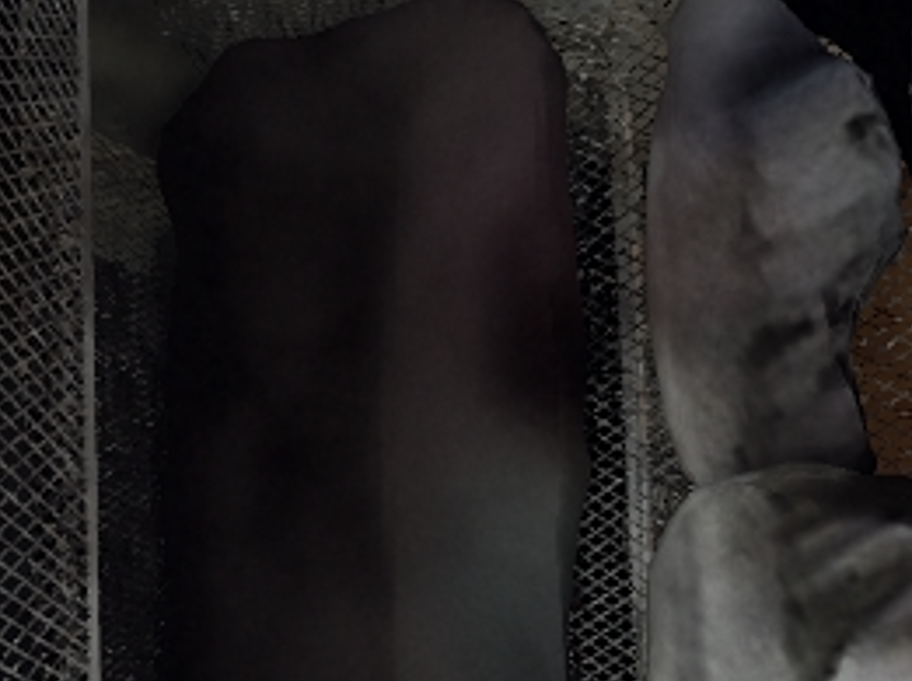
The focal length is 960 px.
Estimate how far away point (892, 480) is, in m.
0.288
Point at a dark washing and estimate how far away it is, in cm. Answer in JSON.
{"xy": [421, 137], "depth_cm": 36.4}
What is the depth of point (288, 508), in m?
0.383
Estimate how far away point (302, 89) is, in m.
0.390
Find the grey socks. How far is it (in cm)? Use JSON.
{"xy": [728, 197], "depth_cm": 30.8}
